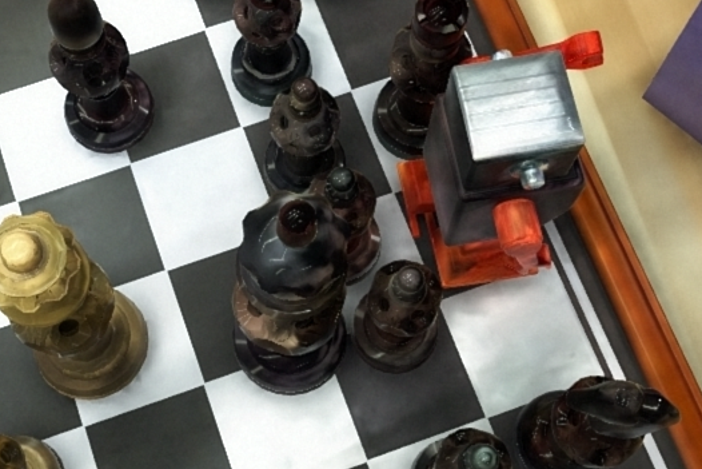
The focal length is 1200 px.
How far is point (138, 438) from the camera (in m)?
0.374
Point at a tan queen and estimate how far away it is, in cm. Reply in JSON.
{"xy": [27, 262], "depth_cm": 28.5}
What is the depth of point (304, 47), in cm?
40.8
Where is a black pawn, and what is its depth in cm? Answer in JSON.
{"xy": [255, 59], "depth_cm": 40.0}
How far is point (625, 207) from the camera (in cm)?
41.7
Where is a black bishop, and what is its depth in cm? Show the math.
Position in the image: (99, 108)
Edges: (60, 84), (129, 51)
Size in pixels = sqrt((129 - 60)**2 + (84 - 51)**2) = 76 px
Real size ~ 2.3 cm
Distance = focal length * real size / size in pixels = 1200 * 2.3 / 76 = 36.3 cm
